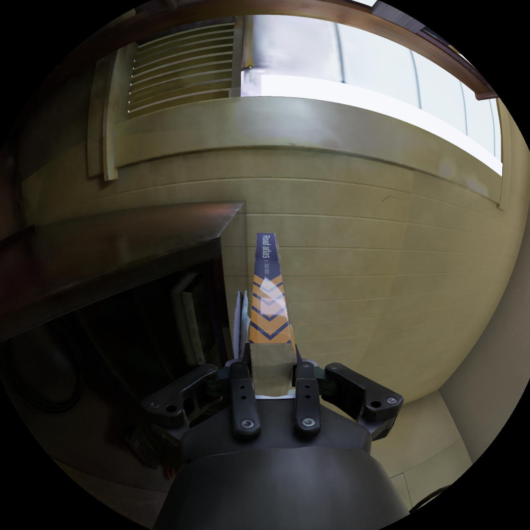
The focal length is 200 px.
From the tips of the fingers, how far forward along the approach axis is the folded paper napkin at (244, 328), in metres? -> 0.152 m
From the tips of the fingers, how far forward along the approach axis is the remote control at (144, 447), in metres? -> 0.078 m
From the tips of the fingers, how far forward along the approach axis is the black cable at (78, 353), in metres? -> 0.022 m
From the tips of the fingers, how far forward along the approach axis is pixel (147, 336), in metres? -> 0.207 m
From the tips of the fingers, how far forward along the approach axis is pixel (268, 269), in metres? -> 0.028 m
From the tips of the fingers, how far forward along the approach axis is pixel (70, 242), in metres? -> 0.016 m
If the gripper were to line up with the folded paper napkin at (244, 328), would it shift left or right? -> left
Test item: indicate whether the black cable at (78, 353) is located left or right of the gripper. -> left
